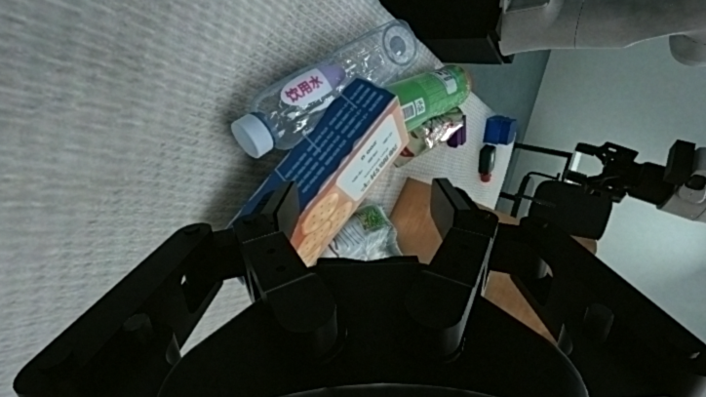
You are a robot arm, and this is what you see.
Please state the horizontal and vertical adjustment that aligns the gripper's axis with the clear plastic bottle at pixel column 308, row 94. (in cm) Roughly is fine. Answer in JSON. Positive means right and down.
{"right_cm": -5, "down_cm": -4}

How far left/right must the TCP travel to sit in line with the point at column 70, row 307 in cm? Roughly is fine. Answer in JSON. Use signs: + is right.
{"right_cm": -21}

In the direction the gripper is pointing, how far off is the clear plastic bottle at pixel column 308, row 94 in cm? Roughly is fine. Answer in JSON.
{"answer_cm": 12}

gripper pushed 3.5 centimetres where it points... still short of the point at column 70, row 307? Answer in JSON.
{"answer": false}

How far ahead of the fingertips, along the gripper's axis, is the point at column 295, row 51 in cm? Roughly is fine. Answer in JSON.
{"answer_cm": 17}

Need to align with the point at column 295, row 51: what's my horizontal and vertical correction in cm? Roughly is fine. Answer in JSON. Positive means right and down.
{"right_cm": -7, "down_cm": -7}

